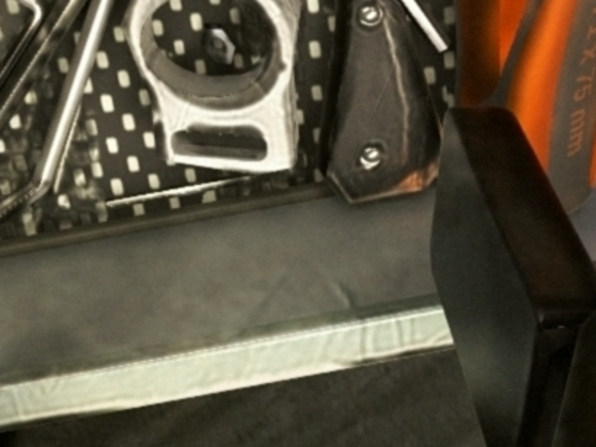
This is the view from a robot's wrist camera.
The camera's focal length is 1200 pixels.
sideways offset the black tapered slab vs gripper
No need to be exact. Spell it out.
Right three centimetres.

